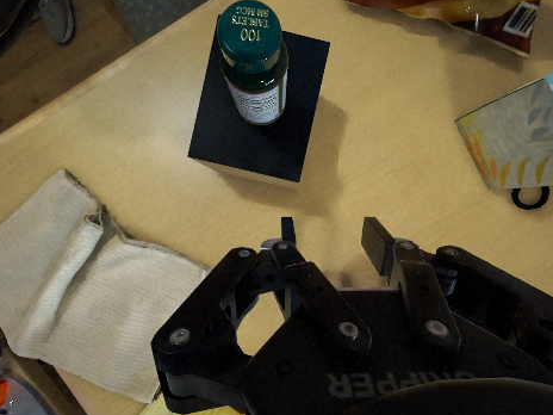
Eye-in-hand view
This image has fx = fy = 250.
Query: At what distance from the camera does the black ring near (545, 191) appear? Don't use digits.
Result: three hundred sixty-two millimetres
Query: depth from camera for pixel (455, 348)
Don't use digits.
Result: sixty-five millimetres
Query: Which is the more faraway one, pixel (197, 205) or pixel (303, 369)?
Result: pixel (197, 205)
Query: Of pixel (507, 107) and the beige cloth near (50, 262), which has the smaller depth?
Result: pixel (507, 107)
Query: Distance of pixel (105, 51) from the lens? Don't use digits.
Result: one thousand one hundred forty-six millimetres
